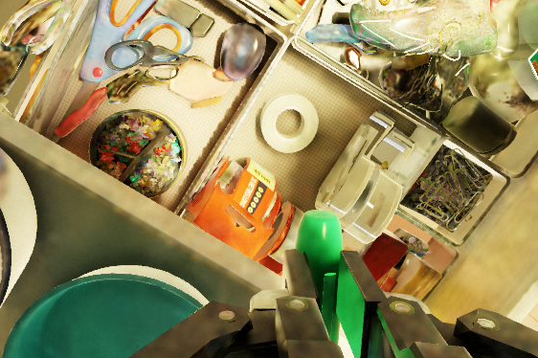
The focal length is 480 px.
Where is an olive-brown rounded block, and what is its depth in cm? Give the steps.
Location: (473, 116)
Edges: (452, 107), (507, 147)
Apparent size = √((507 - 452)² + (147 - 107)²) = 68 px
Actual size ≈ 5.5 cm
Depth = focal length · actual size / apparent size = 480 · 5.5 / 68 = 38.8 cm
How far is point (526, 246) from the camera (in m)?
0.355
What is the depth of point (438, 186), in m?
0.413
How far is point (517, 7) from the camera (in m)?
0.379
